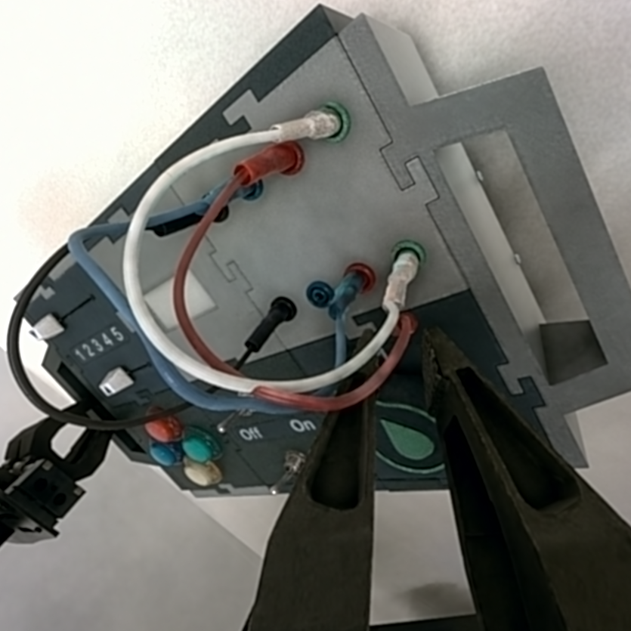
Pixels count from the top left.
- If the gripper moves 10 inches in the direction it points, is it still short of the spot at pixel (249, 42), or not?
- No
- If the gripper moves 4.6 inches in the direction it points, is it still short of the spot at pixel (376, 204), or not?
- No
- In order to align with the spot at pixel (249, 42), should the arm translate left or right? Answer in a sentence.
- Compared with the jaws, the spot at pixel (249, 42) is off to the left.
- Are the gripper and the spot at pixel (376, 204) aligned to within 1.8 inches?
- Yes
